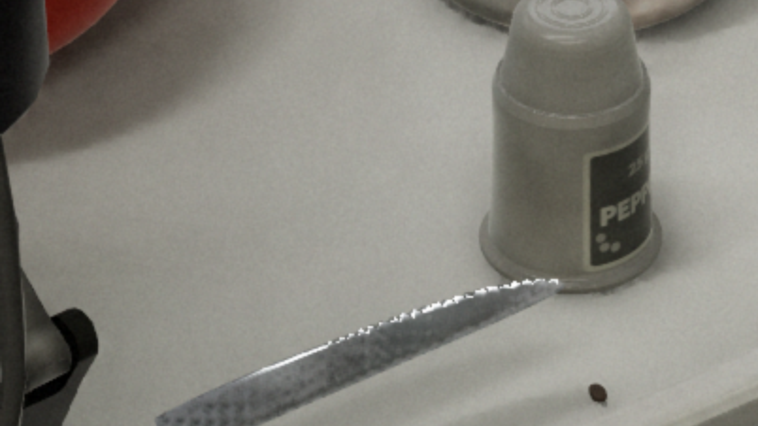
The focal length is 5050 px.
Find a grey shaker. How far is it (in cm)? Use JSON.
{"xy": [553, 70], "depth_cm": 122.6}
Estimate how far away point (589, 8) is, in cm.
123.3
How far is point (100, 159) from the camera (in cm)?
130.1
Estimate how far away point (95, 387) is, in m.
1.223
